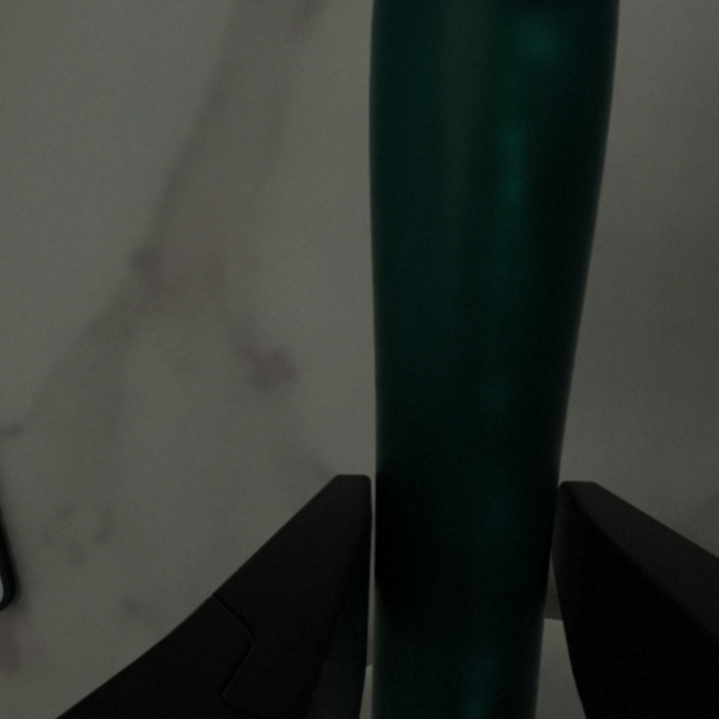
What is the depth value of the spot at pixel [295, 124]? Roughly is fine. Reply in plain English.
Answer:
28 cm from the camera.
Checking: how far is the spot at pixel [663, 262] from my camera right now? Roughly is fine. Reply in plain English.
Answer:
It's 27 cm away.
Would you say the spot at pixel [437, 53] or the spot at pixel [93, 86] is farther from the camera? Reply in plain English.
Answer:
The spot at pixel [93, 86] is the farther one.
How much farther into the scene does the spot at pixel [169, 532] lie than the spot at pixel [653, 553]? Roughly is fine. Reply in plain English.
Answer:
Just about 26 cm.
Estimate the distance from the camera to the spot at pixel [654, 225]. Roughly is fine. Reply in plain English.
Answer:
26 cm from the camera.
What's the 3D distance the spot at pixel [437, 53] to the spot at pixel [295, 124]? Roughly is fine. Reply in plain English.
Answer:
It comes to 21 cm.
